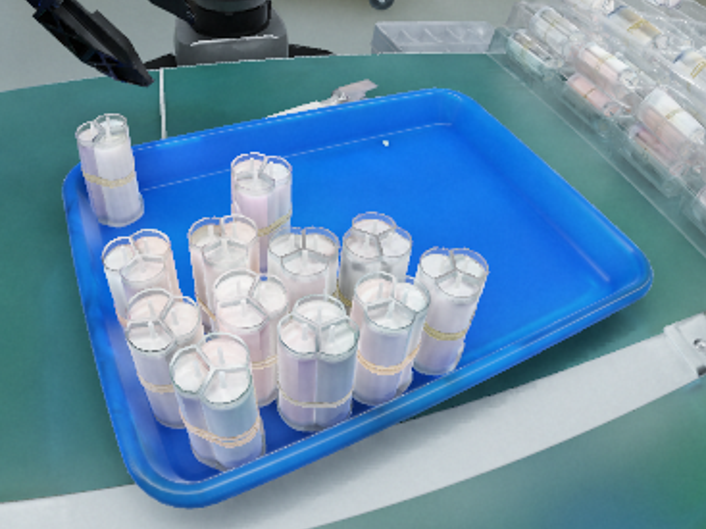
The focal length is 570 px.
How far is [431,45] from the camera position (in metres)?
0.99

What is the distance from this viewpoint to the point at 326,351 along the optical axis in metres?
0.23

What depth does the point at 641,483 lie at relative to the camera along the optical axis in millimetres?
265

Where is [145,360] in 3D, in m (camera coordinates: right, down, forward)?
(-0.087, 0.040, 0.225)

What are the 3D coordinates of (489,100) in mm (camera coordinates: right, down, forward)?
(133, -161, 531)

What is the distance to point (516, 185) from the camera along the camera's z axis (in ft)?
1.39

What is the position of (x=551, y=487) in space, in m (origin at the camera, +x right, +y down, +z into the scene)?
(0.098, 0.116, 0.264)

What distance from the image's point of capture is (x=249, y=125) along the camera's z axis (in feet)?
1.32

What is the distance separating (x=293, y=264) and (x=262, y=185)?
0.06 metres

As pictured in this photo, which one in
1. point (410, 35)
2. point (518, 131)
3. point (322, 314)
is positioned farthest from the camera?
point (410, 35)

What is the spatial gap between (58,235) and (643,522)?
15.49 inches

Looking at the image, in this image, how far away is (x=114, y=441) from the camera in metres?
0.26

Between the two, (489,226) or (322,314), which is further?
(489,226)

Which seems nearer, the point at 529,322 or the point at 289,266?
the point at 289,266

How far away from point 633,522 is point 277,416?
19.1cm

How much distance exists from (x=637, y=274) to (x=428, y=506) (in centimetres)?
20.4

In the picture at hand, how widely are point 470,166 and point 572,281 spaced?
0.13 metres

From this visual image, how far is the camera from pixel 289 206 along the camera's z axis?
1.058 ft

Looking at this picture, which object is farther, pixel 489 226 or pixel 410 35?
pixel 410 35

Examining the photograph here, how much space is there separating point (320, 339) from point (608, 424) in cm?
17.8

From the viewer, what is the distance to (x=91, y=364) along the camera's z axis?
0.951 feet

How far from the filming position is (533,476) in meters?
0.27

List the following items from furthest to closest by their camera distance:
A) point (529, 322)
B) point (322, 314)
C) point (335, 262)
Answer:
1. point (529, 322)
2. point (335, 262)
3. point (322, 314)
